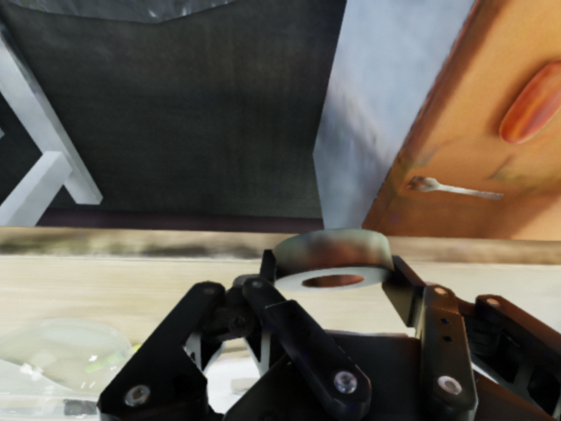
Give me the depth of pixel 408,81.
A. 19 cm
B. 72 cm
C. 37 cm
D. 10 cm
C.
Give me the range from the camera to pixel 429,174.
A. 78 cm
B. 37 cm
B.
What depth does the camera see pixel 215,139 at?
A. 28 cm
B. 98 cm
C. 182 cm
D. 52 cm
B.
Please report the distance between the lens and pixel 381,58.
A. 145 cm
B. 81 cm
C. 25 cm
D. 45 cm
D.
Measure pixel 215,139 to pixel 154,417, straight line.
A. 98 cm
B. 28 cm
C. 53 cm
A.
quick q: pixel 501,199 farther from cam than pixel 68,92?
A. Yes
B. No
B.
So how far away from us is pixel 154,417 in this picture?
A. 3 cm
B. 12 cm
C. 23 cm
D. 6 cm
D.
